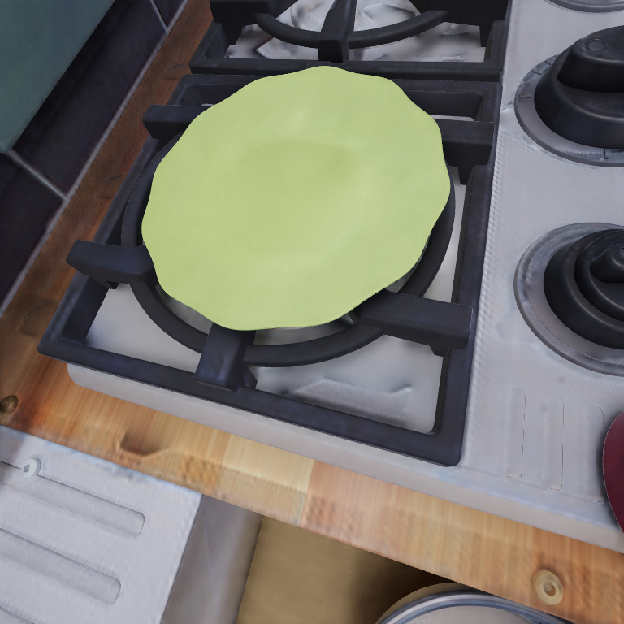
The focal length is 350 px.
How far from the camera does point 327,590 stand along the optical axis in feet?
0.567

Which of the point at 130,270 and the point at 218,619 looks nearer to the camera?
the point at 130,270

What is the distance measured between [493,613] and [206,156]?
187 mm

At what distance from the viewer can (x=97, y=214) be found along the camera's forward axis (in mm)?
165

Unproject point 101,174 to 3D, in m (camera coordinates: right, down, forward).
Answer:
(-0.106, -0.069, 0.175)

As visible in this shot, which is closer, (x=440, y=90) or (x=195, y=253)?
(x=195, y=253)

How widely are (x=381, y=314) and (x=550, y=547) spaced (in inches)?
3.05

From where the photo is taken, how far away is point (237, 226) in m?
0.109

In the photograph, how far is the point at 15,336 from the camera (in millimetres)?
146

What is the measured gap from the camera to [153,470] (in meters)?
0.117

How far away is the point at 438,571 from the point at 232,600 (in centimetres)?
12.2

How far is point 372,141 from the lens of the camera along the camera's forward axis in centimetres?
10.9

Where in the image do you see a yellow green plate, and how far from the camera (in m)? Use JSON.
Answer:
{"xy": [303, 162], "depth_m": 0.114}

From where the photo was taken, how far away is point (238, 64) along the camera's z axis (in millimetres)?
155

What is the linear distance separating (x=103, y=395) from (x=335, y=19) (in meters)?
0.175

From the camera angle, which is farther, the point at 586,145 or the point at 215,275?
the point at 586,145

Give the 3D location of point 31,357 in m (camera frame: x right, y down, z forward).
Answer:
(-0.114, 0.018, 0.141)

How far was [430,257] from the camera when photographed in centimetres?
10.2
